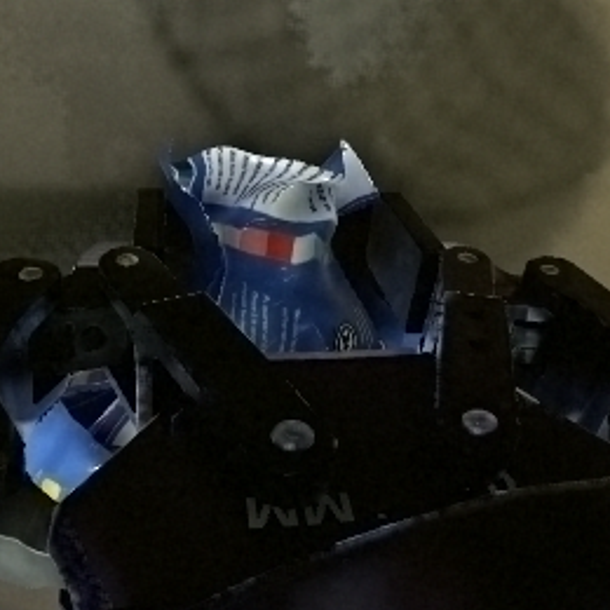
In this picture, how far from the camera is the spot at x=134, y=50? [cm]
13.6 centimetres.
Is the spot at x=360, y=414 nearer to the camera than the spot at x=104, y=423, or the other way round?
The spot at x=360, y=414.
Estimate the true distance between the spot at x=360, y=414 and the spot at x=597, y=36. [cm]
13.3 centimetres.
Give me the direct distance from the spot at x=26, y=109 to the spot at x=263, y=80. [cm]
5.9 centimetres.
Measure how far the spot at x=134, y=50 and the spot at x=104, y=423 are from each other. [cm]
10.0 centimetres.
